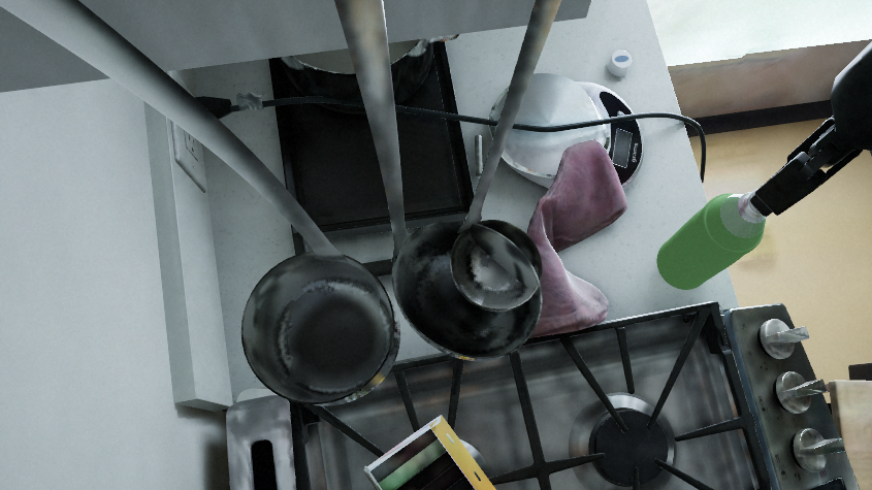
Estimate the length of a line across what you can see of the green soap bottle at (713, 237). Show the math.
Actual size ≈ 6.8 cm
Endpoints: (696, 213), (731, 263)
Size in the image = √((731 - 696)² + (263 - 213)²) = 61 px
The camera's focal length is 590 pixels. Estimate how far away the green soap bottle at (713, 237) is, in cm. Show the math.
Depth = focal length × actual size / size in the image = 590 × 6.8 / 61 = 65.8 cm
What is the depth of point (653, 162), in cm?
79.7
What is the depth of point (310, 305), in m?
0.319
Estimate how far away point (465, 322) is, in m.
0.330
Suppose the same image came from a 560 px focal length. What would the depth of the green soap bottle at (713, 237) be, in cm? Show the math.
Depth = focal length × actual size / size in the image = 560 × 6.8 / 61 = 62.4 cm
